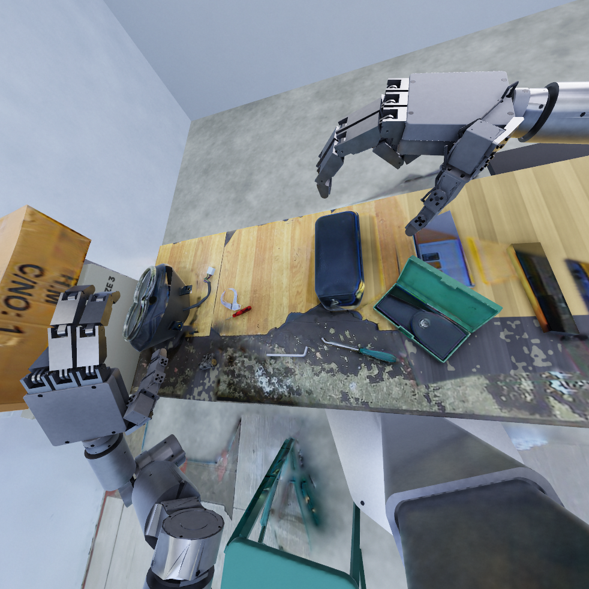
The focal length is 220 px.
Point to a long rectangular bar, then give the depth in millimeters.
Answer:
[544, 288], 343 millimeters

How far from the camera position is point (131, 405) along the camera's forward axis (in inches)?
13.63

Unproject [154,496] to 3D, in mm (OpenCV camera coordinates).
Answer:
(-199, 289, 312)

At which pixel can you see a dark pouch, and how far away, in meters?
[334, 260], 0.450 meters

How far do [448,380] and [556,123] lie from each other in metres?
0.347

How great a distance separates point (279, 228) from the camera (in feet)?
1.973

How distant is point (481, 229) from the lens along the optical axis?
42.4cm

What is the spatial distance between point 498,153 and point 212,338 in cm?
161.0

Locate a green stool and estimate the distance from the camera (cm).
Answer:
(281, 571), 55.4 cm

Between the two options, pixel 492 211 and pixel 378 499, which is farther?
pixel 378 499

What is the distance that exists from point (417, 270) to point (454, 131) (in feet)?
0.688

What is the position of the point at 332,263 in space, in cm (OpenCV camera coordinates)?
(7.9, -6.2, 44.9)

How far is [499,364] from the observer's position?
0.345 m

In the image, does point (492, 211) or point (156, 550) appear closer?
point (156, 550)

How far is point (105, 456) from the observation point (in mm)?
352

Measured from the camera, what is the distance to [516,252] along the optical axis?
0.374m

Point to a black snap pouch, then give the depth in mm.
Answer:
(441,343), 368 mm

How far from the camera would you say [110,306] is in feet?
1.128

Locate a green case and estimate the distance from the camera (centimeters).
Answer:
(460,303), 35.6 centimeters

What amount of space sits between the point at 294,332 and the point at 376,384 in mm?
190

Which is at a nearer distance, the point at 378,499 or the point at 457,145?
the point at 457,145

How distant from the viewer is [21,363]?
0.394 m
